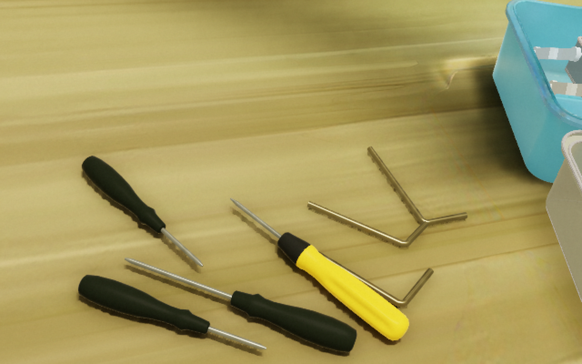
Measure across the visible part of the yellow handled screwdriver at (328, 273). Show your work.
Physical size ≈ 14.0 cm
Edges: (231, 198), (404, 333)
Apparent size = √((404 − 231)² + (333 − 198)²) = 219 px
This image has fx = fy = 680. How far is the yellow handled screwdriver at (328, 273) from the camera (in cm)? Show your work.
Distance = focal length × physical size / apparent size = 680 × 14.0 / 219 = 43.5 cm
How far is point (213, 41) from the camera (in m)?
0.582
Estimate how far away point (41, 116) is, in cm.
48.5
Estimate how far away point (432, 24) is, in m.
0.660
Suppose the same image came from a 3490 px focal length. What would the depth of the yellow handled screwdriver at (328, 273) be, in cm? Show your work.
Distance = focal length × physical size / apparent size = 3490 × 14.0 / 219 = 223.1 cm
